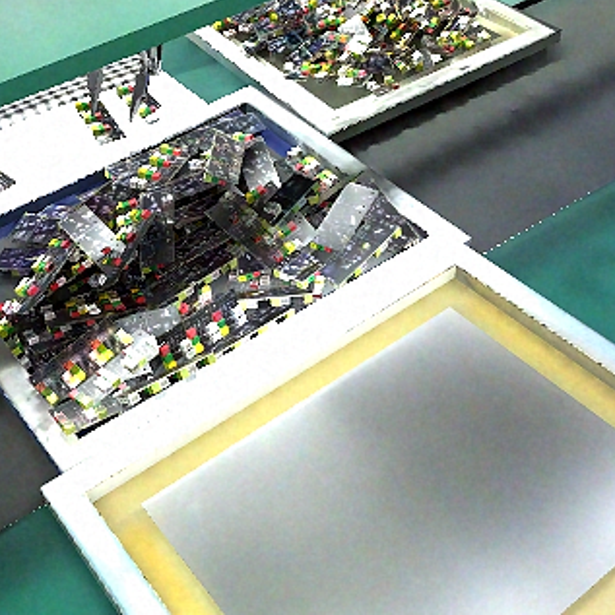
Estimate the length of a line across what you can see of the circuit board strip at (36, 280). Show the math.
Real size ≈ 10.6 cm
Endpoints: (13, 314), (66, 240)
Size in the image = √((66 − 13)² + (314 − 240)²) = 91 px
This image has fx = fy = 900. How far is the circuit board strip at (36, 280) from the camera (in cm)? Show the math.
Depth = focal length × real size / size in the image = 900 × 10.6 / 91 = 104.8 cm
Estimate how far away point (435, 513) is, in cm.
77.3
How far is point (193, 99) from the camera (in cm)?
125.8
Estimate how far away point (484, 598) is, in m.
0.715
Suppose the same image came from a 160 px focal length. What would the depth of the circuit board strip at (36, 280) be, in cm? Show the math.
Depth = focal length × real size / size in the image = 160 × 10.6 / 91 = 18.6 cm
